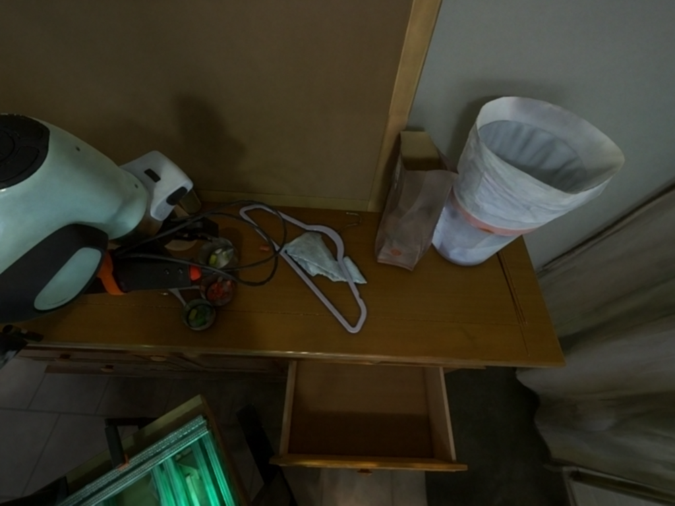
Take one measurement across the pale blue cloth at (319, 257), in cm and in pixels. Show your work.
Physical size ≈ 15.7 cm
Edges: (294, 239), (344, 275)
Apparent size = √((344 - 294)² + (275 - 239)²) = 62 px
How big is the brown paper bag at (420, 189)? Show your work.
Physical size ≈ 29.1 cm
Edges: (403, 267), (432, 140)
Apparent size = √((432 - 403)² + (267 - 140)²) = 130 px
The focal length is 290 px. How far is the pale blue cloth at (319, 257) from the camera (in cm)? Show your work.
Distance from the camera = focal length × physical size / apparent size = 290 × 15.7 / 62 = 73.4 cm
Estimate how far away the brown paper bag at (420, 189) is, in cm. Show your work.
Distance from the camera = focal length × physical size / apparent size = 290 × 29.1 / 130 = 64.9 cm
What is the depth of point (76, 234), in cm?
26.2
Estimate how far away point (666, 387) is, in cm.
87.7
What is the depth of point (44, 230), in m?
0.24
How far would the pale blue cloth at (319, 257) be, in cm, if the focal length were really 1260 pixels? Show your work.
Distance from the camera = focal length × physical size / apparent size = 1260 × 15.7 / 62 = 319.1 cm
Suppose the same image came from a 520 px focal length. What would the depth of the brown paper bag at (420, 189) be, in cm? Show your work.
Distance from the camera = focal length × physical size / apparent size = 520 × 29.1 / 130 = 116.4 cm
